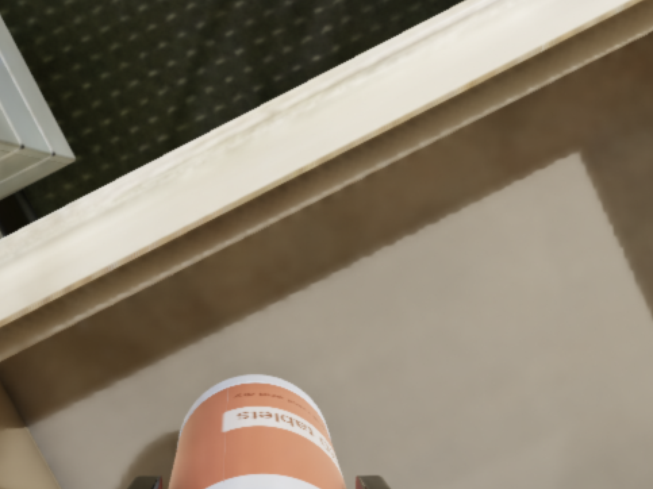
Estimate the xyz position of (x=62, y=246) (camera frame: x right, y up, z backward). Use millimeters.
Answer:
(-62, 0, -144)

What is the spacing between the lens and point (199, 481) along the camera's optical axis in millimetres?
140

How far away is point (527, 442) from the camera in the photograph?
10.91 inches

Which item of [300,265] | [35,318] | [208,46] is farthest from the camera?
[208,46]

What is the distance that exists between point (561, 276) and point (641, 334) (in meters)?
0.04

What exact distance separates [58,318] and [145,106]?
66.9cm

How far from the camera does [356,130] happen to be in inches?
5.91

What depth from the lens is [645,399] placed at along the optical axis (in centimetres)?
28.2

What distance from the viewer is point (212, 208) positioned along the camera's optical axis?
0.15 metres

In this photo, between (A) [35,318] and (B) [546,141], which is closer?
(A) [35,318]

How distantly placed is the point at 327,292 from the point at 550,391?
10.4 cm

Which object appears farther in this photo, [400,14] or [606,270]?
[400,14]

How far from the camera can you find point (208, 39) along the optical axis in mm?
792

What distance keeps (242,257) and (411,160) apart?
3.14 inches

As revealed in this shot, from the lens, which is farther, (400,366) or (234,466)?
(400,366)

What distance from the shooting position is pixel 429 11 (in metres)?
0.82

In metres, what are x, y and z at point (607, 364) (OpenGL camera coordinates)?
(0.118, -0.051, -0.279)

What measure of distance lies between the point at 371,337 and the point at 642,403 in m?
0.12

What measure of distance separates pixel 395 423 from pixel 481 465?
4.2cm

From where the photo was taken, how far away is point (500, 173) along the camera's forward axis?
27.1 centimetres

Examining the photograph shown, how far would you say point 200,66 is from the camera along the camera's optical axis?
0.79 meters

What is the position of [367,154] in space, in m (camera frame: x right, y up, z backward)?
(0.010, 0.024, -0.173)

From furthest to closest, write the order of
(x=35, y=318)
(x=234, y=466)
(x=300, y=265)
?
1. (x=300, y=265)
2. (x=35, y=318)
3. (x=234, y=466)
